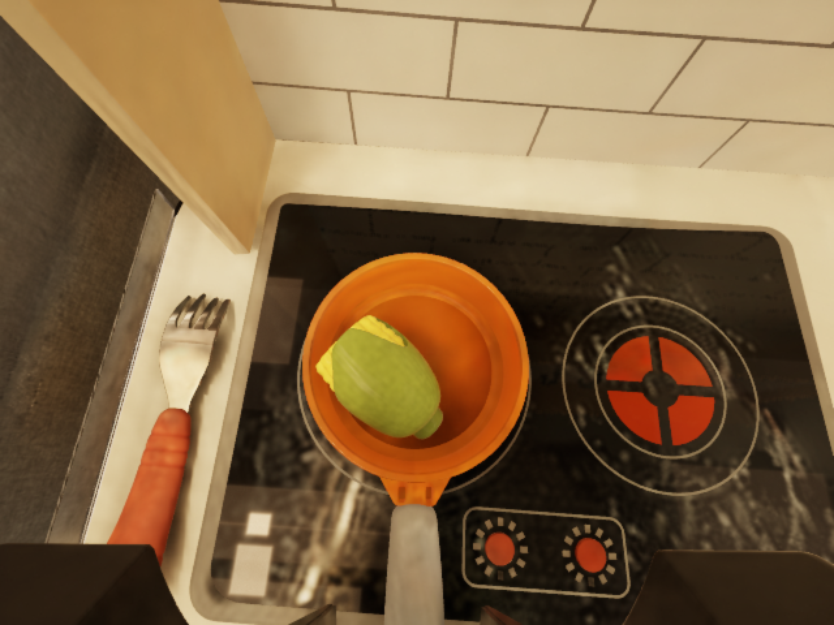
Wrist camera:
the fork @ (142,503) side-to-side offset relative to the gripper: left: 10.5 centimetres
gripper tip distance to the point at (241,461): 8.8 centimetres
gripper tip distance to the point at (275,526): 6.3 centimetres
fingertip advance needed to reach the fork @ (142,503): 2.7 centimetres
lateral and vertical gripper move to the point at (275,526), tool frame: left: 5.4 centimetres; up: 1.0 centimetres
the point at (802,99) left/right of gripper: right
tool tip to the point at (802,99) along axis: 8.6 centimetres
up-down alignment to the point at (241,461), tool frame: up: 3.2 centimetres
